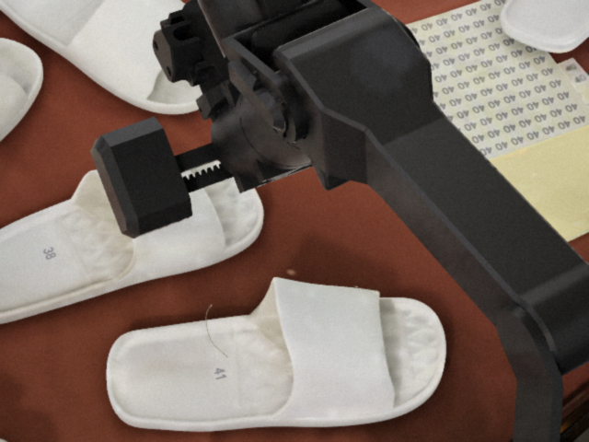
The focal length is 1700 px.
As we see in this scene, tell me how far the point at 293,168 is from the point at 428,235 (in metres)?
0.178

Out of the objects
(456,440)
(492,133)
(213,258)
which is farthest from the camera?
(492,133)

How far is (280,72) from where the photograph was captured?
0.831m

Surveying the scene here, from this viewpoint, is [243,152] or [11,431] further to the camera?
[11,431]

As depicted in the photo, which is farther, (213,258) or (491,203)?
(213,258)

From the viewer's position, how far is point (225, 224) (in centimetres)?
129.1

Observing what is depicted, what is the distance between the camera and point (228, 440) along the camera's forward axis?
1189 millimetres

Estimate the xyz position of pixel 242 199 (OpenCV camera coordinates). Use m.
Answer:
(-0.040, -0.017, 1.303)

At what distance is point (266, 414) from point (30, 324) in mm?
196

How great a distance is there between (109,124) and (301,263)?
208 mm

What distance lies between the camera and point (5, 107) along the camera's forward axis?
134.2 cm

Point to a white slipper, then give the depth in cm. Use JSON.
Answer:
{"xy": [323, 330], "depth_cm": 118.7}

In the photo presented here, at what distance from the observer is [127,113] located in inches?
54.06

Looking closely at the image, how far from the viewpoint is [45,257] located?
4.182 feet

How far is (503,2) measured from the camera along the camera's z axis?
1.441 metres

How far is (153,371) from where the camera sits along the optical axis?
1.212 metres

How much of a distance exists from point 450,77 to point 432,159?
2.033ft

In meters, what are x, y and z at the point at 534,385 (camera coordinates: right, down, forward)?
(0.103, 0.070, 0.727)
